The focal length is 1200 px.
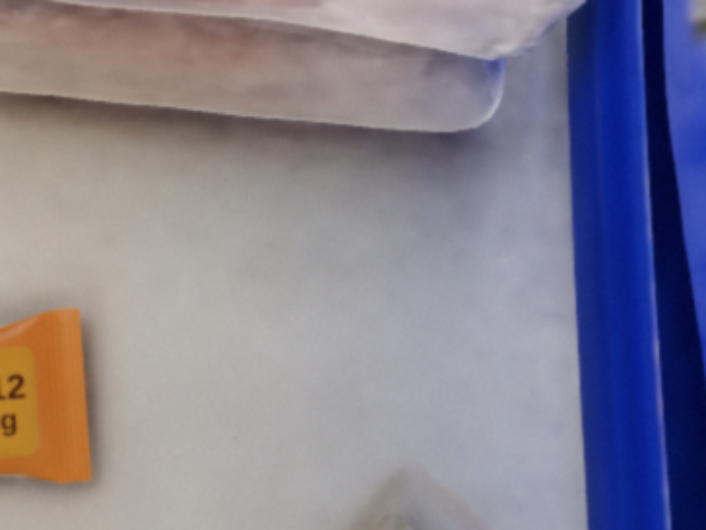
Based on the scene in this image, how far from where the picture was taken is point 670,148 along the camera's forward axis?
0.354 metres

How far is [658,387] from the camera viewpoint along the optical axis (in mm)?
265

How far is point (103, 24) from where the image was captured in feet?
0.901

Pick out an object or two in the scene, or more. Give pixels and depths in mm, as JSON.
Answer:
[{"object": "orange snack packet", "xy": [26, 373], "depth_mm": 298}]

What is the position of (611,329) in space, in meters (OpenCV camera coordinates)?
(0.054, 0.013, 0.263)

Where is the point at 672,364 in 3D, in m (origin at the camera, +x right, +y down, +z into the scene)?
(0.087, 0.027, 0.345)

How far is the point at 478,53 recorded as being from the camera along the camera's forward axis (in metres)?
0.269

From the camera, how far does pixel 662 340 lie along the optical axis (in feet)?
1.134

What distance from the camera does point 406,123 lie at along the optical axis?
317 mm

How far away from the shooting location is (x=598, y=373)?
26.4cm

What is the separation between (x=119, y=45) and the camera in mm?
281

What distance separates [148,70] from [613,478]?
14.3 cm
